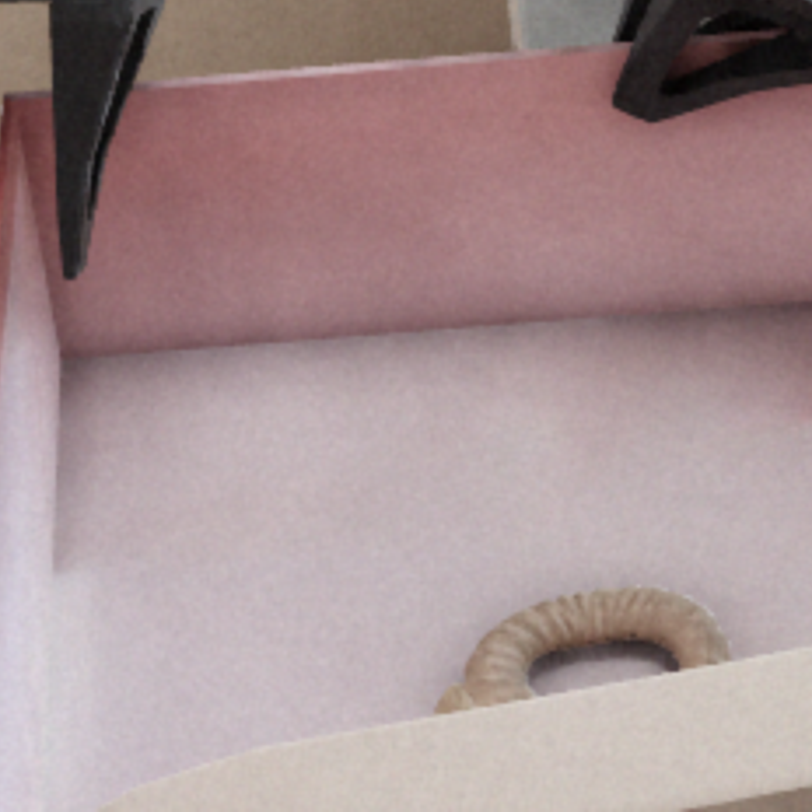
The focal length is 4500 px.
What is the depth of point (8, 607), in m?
1.151
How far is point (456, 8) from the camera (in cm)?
194.1
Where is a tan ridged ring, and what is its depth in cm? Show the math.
Position in the image: (509, 680)
Opposite edges: (465, 662), (713, 616)
Size in the image = √((713 - 465)² + (662 - 616)²) = 252 px
Physical size ≈ 6.8 cm
Distance = focal length · physical size / size in the image = 4500 · 6.8 / 252 = 121.4 cm
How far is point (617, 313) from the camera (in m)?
1.295
